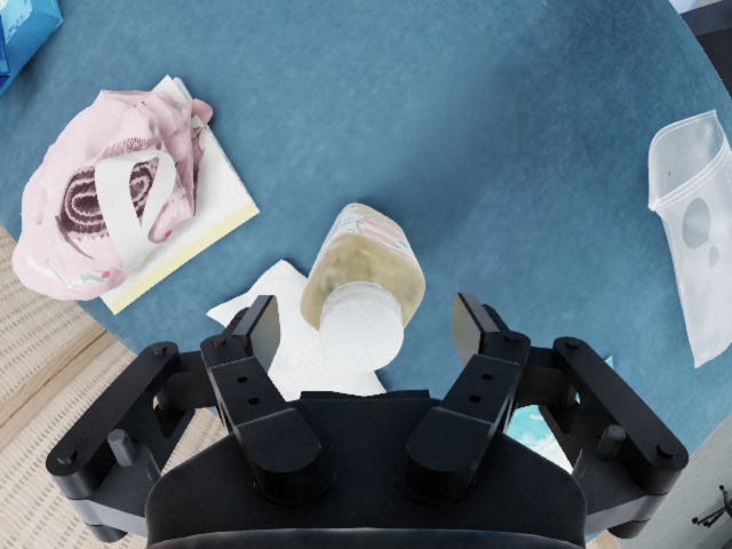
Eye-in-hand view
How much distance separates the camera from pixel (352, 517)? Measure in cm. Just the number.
5.2

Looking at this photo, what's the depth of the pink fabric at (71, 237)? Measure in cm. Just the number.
21.6

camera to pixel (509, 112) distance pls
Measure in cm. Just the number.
28.9

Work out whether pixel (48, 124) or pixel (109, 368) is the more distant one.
pixel (109, 368)

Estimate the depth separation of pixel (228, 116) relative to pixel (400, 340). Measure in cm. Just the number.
13.1

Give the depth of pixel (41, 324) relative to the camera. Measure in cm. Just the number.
56.2

